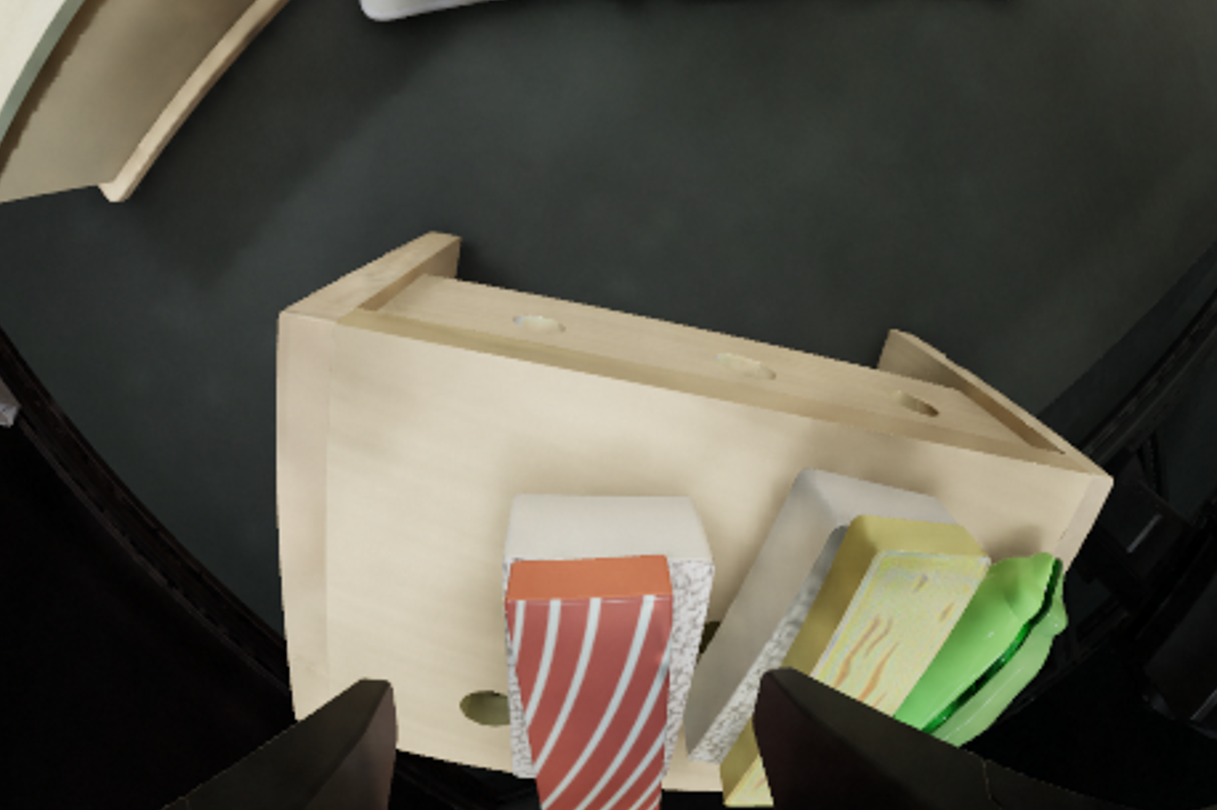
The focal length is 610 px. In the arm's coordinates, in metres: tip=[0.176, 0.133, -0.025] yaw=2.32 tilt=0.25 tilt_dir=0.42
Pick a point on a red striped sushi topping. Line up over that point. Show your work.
Red striped sushi topping: pixel (580, 657)
Going straight down, the gripper lands at: (581, 635)
Offset right in the image: about -0.001 m
Offset up in the image: about -0.005 m
Image right, in the arm's axes = (cos(yaw), sin(yaw)) = (cos(2.32), sin(2.32)) = (-0.681, 0.732)
Image up, in the arm's axes = (-sin(yaw), cos(yaw)) = (-0.732, -0.681)
Move = offset right * image right + offset up * image up = -0.001 * (-0.681, 0.732) + (-0.005) * (-0.732, -0.681) = (0.004, 0.003) m
Target = tip + move = (0.176, 0.133) + (0.004, 0.003) = (0.180, 0.136) m
Distance to move = sqrt(0.004^2 + 0.003^2) = 0.005 m
Already lined up (within 0.02 m)? 0.005 < 0.02, so yes
